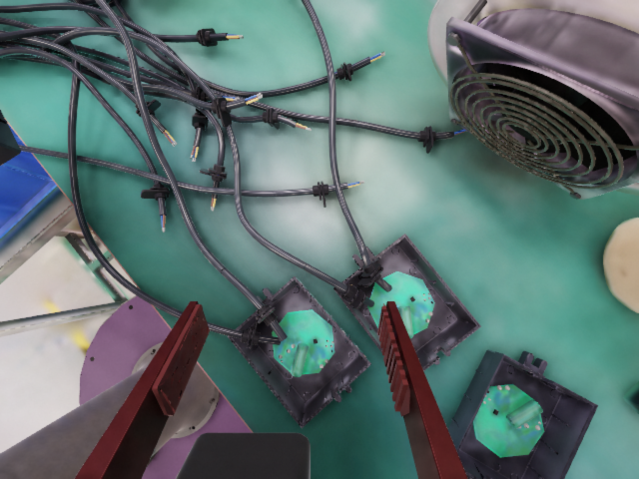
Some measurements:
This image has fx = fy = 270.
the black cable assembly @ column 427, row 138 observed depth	234 millimetres.
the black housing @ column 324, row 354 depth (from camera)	227 millimetres.
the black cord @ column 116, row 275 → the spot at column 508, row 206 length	355 millimetres.
